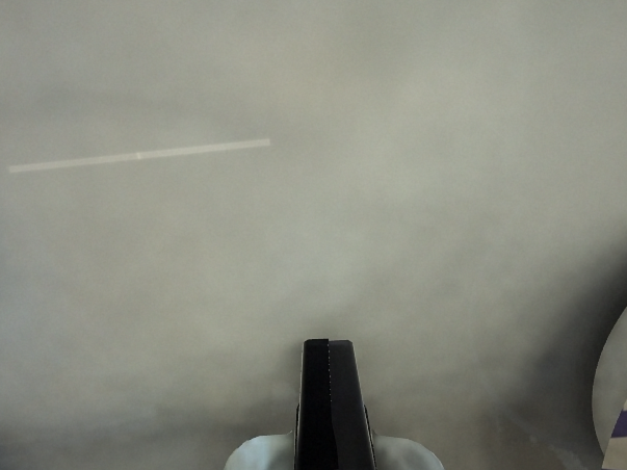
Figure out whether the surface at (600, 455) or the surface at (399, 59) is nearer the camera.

The surface at (399, 59).

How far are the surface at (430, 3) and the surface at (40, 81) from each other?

9.3 centimetres.

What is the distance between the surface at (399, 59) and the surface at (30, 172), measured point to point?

9.7 centimetres.

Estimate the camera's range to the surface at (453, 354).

10.8 centimetres.

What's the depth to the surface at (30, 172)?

9.0 centimetres.

